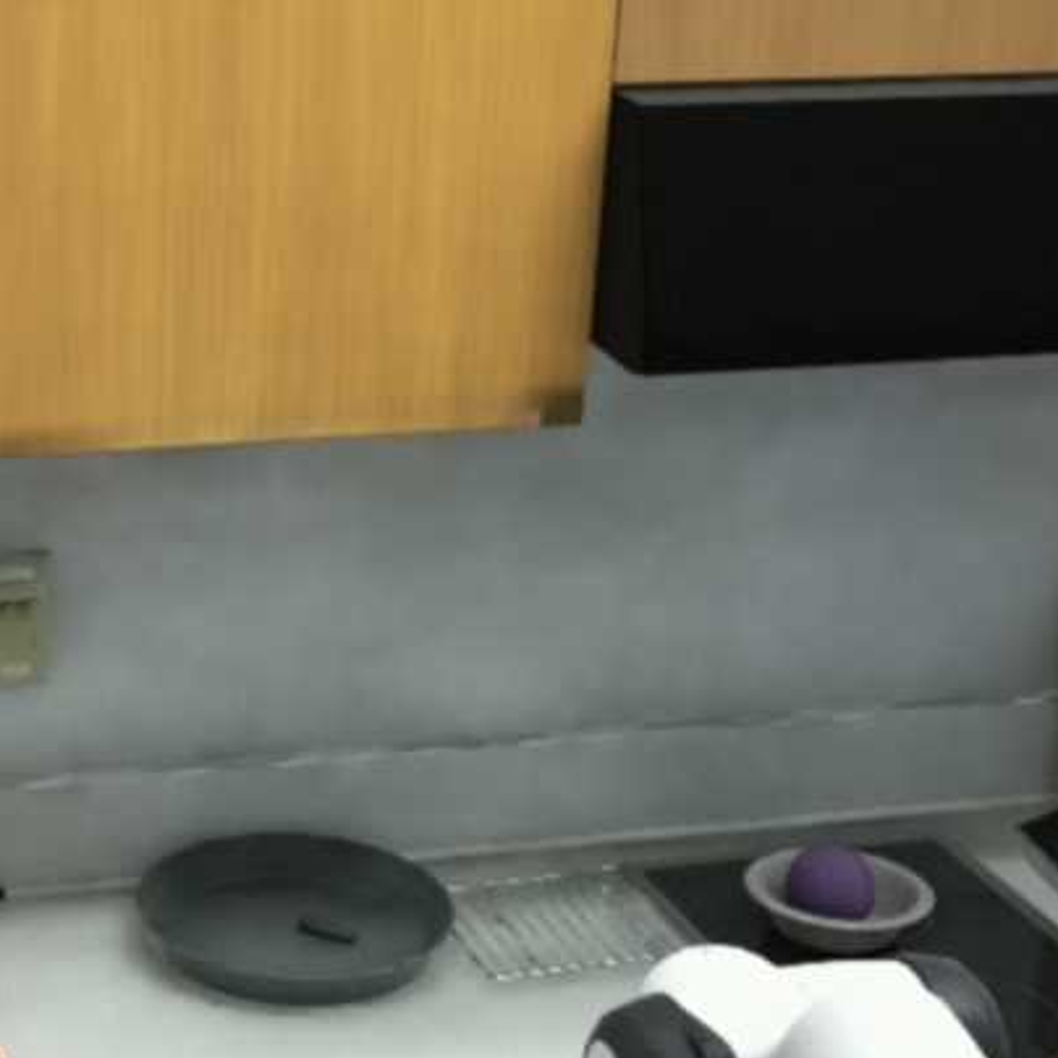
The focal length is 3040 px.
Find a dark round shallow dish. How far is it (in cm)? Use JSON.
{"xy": [234, 891], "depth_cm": 250.8}
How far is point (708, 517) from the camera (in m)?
2.57
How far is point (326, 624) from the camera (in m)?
2.51
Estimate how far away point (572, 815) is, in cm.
261.6
